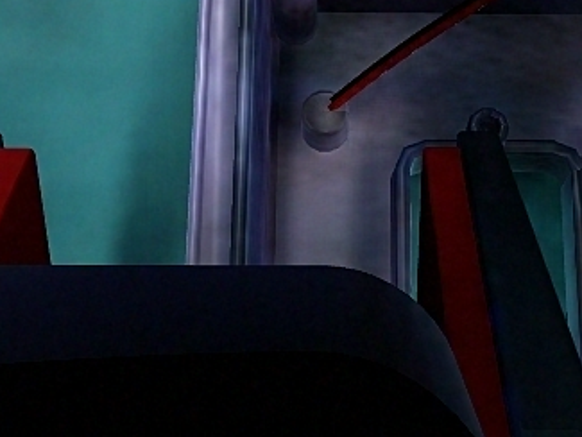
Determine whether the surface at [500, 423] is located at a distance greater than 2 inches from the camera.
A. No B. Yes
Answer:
B.
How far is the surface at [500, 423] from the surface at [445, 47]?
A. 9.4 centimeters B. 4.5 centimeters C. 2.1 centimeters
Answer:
A.
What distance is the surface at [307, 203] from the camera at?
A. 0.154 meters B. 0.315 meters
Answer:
A.
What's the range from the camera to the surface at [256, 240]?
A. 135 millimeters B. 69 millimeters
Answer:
A.
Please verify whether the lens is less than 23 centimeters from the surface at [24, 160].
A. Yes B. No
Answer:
A.
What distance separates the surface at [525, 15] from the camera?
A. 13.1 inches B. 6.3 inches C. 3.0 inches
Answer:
B.
